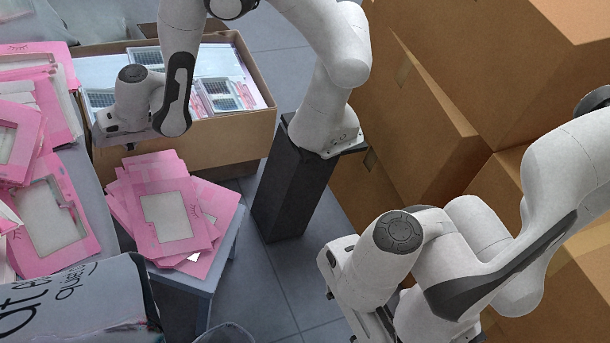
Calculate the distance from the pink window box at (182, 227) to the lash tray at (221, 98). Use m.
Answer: 0.47
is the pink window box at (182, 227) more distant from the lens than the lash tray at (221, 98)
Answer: no
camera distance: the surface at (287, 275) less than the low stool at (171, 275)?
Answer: no
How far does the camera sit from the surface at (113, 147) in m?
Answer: 1.73
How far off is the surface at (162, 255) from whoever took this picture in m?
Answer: 1.57
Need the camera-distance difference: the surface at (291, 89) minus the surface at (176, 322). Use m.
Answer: 0.73
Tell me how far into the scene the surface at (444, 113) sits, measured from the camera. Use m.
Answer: 1.59
